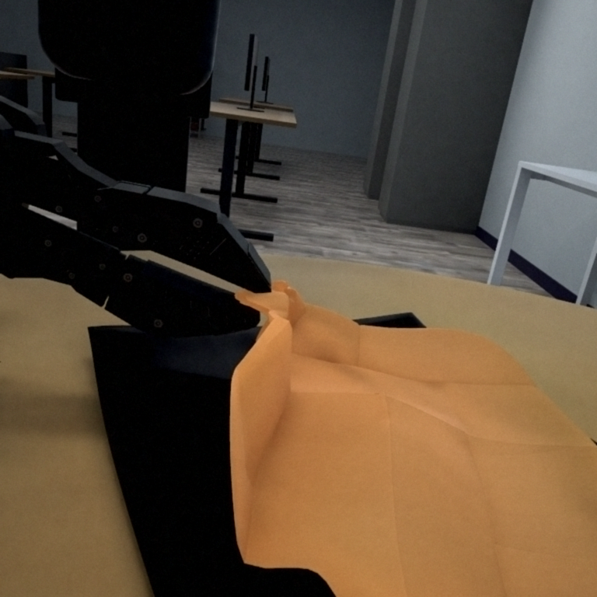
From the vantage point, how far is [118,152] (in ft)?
2.555

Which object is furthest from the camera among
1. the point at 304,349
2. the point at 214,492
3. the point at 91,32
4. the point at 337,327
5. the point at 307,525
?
the point at 91,32

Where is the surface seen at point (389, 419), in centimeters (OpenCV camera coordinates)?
(3.6, 4.9, 22.8)

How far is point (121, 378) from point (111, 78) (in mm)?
419

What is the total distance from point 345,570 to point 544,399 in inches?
6.71

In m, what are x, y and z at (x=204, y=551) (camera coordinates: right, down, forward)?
(-0.033, 0.088, 0.197)

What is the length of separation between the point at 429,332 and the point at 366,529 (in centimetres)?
18.5

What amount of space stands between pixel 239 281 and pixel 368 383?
0.083m

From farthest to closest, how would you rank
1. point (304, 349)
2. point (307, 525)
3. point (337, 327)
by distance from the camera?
1. point (337, 327)
2. point (304, 349)
3. point (307, 525)

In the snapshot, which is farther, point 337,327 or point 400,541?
point 337,327

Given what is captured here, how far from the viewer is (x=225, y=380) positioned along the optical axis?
1.044 ft

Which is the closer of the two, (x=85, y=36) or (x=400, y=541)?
(x=400, y=541)

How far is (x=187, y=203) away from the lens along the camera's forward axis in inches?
10.62

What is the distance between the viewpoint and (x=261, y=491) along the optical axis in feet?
0.662

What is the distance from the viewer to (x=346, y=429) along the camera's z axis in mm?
225

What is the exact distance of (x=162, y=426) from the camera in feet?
0.874

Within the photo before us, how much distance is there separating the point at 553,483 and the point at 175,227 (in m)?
0.202

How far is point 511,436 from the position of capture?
26.2cm

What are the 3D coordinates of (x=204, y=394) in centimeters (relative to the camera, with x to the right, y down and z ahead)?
(-4.9, 5.1, 29.9)

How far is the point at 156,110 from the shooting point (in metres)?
0.725

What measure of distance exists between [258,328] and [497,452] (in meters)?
0.190

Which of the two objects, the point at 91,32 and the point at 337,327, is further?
the point at 91,32

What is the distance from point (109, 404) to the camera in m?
0.284
